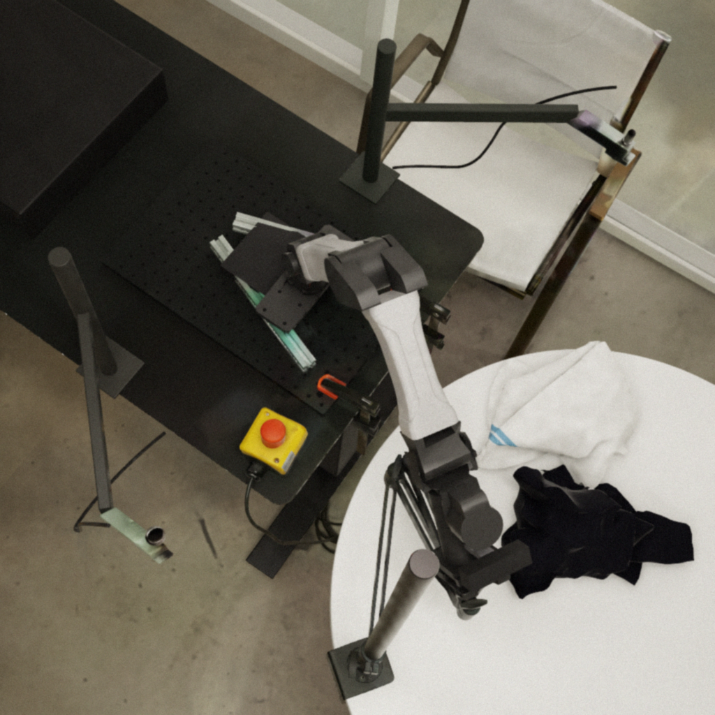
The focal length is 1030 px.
I want to know how far the black cloth at [579, 535] is from the red emergency stop button at [275, 440]. Report lengths in m.
0.49 meters
What's the camera depth reading for the red emergency stop button at [275, 440], in m?
1.52 meters
Can you see whether the white cloth at [570, 400] or the point at [512, 24] is farther from the camera?
the point at [512, 24]
How far into the scene is the black cloth at [579, 535], counting from the camera, in m?
1.58 meters
